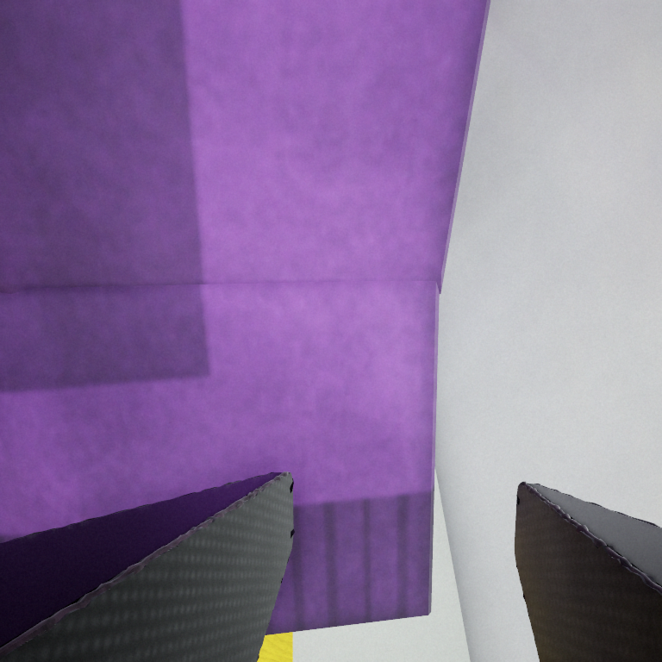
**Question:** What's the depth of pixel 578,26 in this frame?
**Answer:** Approximately 1056 mm.

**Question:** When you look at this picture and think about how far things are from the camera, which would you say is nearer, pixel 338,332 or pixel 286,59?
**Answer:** It's pixel 286,59.

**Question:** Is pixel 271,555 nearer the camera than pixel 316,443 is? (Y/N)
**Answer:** Y

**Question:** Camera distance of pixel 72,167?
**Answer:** That's 104 mm.

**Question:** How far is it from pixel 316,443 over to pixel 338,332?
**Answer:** The distance is about 22 mm.

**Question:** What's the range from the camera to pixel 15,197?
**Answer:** The depth is 106 mm.

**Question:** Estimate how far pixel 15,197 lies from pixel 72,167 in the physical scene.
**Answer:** Roughly 10 mm.

